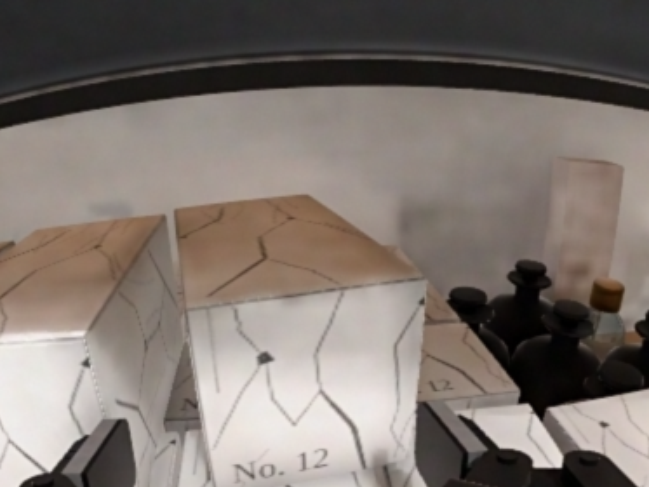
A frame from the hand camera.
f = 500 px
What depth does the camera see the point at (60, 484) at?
8.6 cm
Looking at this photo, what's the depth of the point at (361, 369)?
16.2 cm
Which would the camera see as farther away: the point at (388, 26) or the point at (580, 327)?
The point at (580, 327)
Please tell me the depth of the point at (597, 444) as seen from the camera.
18.3 cm
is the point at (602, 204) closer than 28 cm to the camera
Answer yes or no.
No
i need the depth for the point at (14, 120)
42.7 cm
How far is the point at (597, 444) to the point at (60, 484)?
20.3 cm
